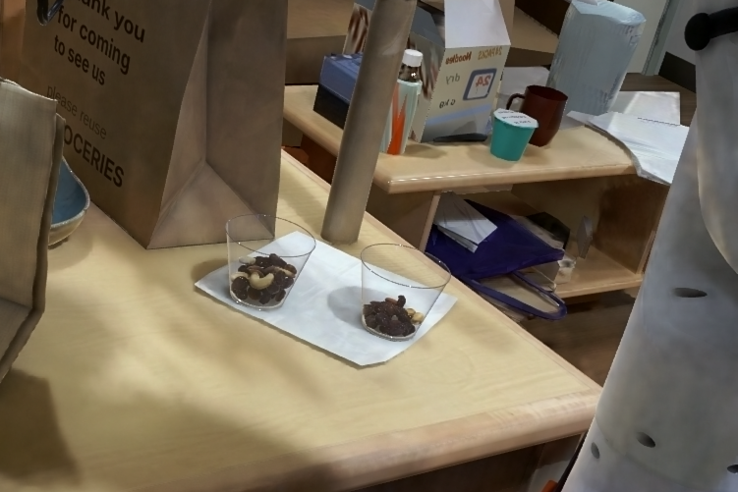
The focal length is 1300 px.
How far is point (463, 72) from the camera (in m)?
2.72
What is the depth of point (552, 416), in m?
1.19
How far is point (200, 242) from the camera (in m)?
1.36
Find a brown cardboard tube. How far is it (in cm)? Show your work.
Pixel: (386, 66)
Opposite edges: (347, 110), (387, 119)
Size in the image = √((387 − 347)² + (119 − 110)²) = 41 px
Actual size ≈ 4.2 cm
Depth = focal length × actual size ÷ size in the image = 1300 × 4.2 ÷ 41 = 133.2 cm
